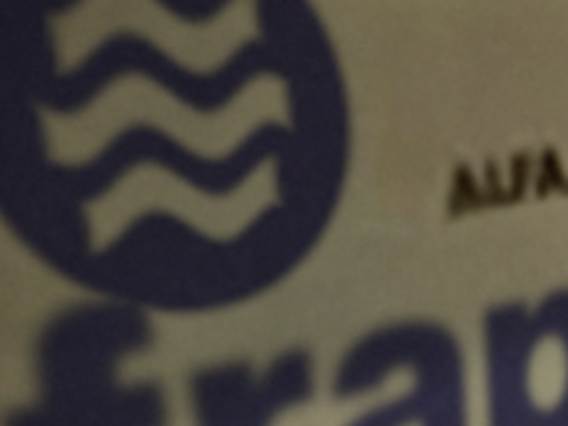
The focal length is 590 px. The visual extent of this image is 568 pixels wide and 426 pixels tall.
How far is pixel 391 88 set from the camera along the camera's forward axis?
6.9 cm

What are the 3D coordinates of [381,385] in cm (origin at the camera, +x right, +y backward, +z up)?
(1.3, -7.4, -2.2)

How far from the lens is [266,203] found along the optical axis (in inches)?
2.65

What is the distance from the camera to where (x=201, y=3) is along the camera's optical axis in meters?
0.063

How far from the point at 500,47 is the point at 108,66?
0.151 feet

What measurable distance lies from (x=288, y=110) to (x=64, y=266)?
0.028 metres

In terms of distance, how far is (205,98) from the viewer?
0.211 feet

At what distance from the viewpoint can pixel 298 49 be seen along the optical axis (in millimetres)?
66

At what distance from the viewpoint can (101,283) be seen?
0.209 ft

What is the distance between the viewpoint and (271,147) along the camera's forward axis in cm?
6.7

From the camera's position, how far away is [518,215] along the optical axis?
2.99 inches

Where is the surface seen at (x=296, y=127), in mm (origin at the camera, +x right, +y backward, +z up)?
(2, -67, 9)

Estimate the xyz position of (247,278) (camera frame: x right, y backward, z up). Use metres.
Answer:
(-0.004, -0.068, -0.008)

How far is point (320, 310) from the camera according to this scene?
0.231 ft
